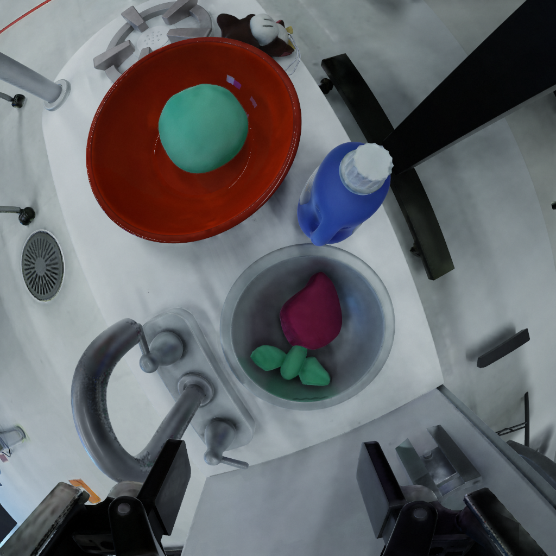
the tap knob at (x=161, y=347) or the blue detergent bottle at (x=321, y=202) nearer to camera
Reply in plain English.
The blue detergent bottle, it seems.
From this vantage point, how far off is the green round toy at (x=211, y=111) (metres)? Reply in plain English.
It's 0.157 m away.
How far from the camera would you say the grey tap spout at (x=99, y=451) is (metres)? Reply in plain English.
It's about 0.100 m away.
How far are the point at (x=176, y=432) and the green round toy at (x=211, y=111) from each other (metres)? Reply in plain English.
Best guess: 0.218 m.
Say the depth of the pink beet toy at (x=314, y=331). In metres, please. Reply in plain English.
Approximately 0.273 m.
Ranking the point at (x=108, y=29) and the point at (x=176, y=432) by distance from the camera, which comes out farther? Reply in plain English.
The point at (x=108, y=29) is the farther one.
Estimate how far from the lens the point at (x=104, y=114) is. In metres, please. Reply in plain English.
Depth: 0.167 m.
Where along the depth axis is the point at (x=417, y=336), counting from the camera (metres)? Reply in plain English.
The point at (x=417, y=336) sits about 0.257 m away.
